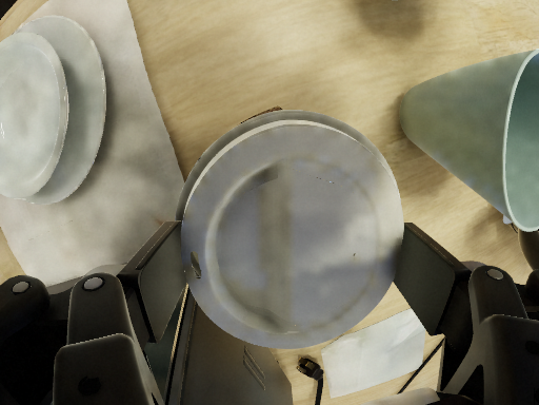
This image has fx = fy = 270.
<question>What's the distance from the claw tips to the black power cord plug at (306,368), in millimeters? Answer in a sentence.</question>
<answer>Right now, the black power cord plug at (306,368) is 260mm from the gripper tips.</answer>
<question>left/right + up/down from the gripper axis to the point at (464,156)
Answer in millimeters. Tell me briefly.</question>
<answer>The gripper should go 87mm right and 33mm up.</answer>
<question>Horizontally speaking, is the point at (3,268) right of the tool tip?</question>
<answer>No.</answer>
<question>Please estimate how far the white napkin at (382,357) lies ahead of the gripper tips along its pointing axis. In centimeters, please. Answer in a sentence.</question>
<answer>The forward distance from the fingertips along the gripper's pointing direction to the white napkin at (382,357) is 13.5cm.</answer>
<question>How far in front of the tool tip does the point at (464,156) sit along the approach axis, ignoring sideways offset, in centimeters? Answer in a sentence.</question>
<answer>The fingertips would draw level with the point at (464,156) after a forward move of 1.5cm.</answer>
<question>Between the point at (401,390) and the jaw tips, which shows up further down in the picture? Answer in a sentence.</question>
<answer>In the picture, the point at (401,390) appears further down.</answer>
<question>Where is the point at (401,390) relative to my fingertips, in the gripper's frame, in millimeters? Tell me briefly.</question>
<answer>Move the gripper 218mm right, 364mm down and 141mm forward.</answer>
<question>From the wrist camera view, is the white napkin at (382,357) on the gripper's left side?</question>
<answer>No.</answer>
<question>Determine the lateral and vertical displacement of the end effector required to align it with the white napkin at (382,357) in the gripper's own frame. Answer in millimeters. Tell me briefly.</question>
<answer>Move the gripper 146mm right and 245mm down.</answer>
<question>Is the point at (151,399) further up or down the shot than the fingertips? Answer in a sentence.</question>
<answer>In the shot, the point at (151,399) appears further down.</answer>
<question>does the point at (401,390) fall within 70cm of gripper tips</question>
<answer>Yes.</answer>
